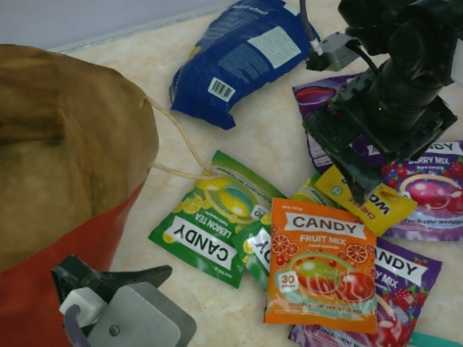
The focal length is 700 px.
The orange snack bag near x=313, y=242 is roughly 4.8 inches across.
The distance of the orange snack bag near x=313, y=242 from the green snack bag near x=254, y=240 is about 2.8 inches.
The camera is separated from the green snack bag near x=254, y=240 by 33.0 inches.
